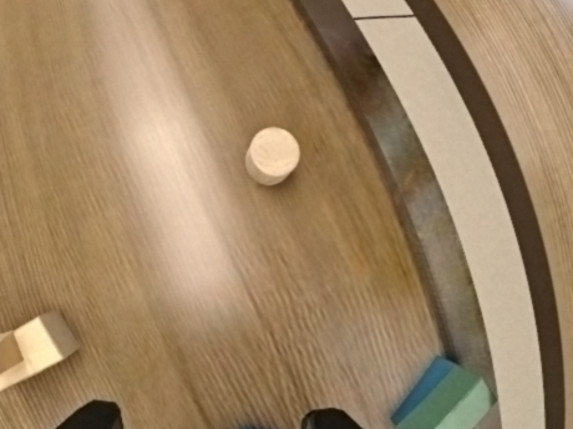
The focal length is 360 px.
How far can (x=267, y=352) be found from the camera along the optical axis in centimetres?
22.5

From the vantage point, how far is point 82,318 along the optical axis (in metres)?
0.20

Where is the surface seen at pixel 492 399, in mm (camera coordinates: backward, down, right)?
(-192, 122, 141)

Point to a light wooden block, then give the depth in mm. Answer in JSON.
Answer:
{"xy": [36, 341], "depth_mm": 168}

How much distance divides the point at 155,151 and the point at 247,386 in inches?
6.64

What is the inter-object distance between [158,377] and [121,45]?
23.7 cm

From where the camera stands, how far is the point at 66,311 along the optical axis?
20.0 cm

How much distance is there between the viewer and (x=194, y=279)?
0.22 meters

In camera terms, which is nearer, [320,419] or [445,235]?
[320,419]

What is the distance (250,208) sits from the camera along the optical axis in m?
0.23

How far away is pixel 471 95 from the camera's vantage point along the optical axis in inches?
4.96

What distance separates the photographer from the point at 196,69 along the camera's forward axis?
0.23 metres

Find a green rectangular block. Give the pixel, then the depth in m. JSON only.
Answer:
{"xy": [445, 422], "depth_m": 0.184}

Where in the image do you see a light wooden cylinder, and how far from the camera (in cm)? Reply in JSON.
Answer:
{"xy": [263, 152], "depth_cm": 20.3}

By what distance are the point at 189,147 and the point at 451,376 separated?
23.6 centimetres

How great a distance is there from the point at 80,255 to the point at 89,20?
180 millimetres

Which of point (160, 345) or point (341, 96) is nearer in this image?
point (160, 345)

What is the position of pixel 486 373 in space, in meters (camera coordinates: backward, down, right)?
(-0.259, 0.137, 0.177)

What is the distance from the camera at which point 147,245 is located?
21.5 centimetres

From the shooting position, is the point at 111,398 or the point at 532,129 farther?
the point at 111,398
